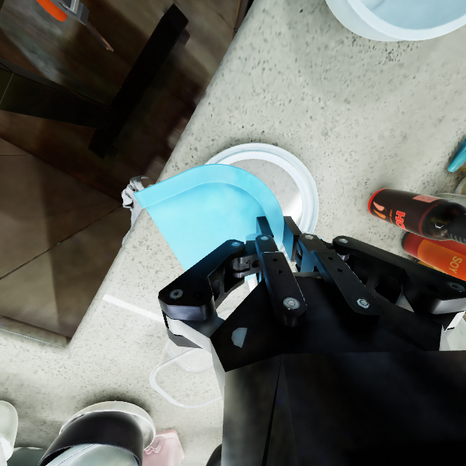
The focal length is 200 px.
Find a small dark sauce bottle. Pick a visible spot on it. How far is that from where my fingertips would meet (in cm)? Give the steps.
Where the fingertips would meet: at (273, 227), depth ~ 16.9 cm
Small dark sauce bottle: at (428, 215), depth ~ 21.6 cm
Ahead = object depth - fingertip depth = 21.6 - 16.9 = 4.7 cm
Right of the fingertips ~ 18.0 cm
Down from the fingertips ~ -1.4 cm
Distance = sqrt(ahead**2 + right**2 + down**2) = sqrt(4.7**2 + 18.0**2 + (-1.4)**2) = 18.7 cm
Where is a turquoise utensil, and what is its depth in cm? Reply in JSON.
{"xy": [461, 158], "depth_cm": 27.7}
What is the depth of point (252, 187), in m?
0.143
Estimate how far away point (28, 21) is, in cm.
79.2
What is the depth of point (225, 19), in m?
0.853
